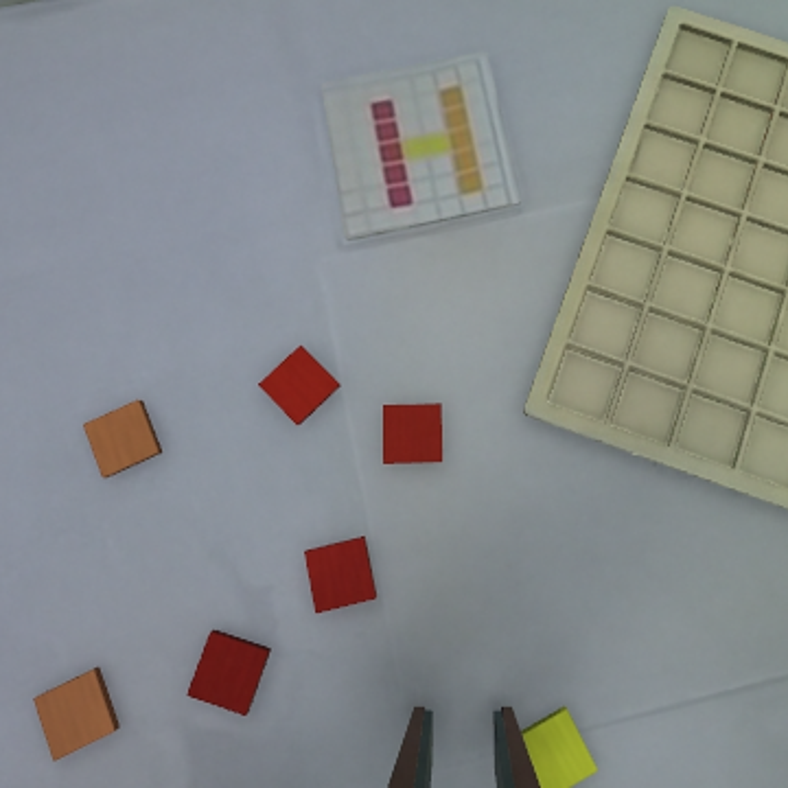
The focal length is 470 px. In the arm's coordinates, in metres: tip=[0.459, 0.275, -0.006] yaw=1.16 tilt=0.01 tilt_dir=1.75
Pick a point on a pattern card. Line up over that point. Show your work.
Pattern card: pixel (452, 152)
Where the gripper would land: (462, 715)
Gap right in the picture ≈ -0.004 m
Gap up in the picture ≈ 0.250 m
Picture right, in the arm's axes = (cos(yaw), sin(yaw)) = (cos(1.16), sin(1.16)) = (0.399, 0.917)
Picture up, in the arm's axes = (-sin(yaw), cos(yaw)) = (-0.917, 0.399)
Move = gap right × picture right + gap up × picture up = -0.004 × (0.399, 0.917) + 0.250 × (-0.917, 0.399) = (-0.231, 0.096) m
Target = tip + move = (0.459, 0.275) + (-0.231, 0.096) = (0.228, 0.371) m
Length of the move = √((-0.231)² + 0.096²) = 0.250 m
Lined up before moving (within 0.02 m)? 0.250 ≥ 0.02, so no
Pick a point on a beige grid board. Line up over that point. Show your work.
Beige grid board: pixel (712, 320)
Where the gripper would land: (462, 715)
Gap right in the picture ≈ 0.113 m
Gap up in the picture ≈ 0.166 m
Picture right, in the arm's axes = (cos(yaw), sin(yaw)) = (cos(1.16), sin(1.16)) = (0.399, 0.917)
Picture up, in the arm's axes = (-sin(yaw), cos(yaw)) = (-0.917, 0.399)
Move = gap right × picture right + gap up × picture up = 0.113 × (0.399, 0.917) + 0.166 × (-0.917, 0.399) = (-0.107, 0.170) m
Target = tip + move = (0.459, 0.275) + (-0.107, 0.170) = (0.352, 0.445) m
Length of the move = √((-0.107)² + 0.170²) = 0.201 m
Lined up before moving (within 0.02 m)? 0.201 ≥ 0.02, so no
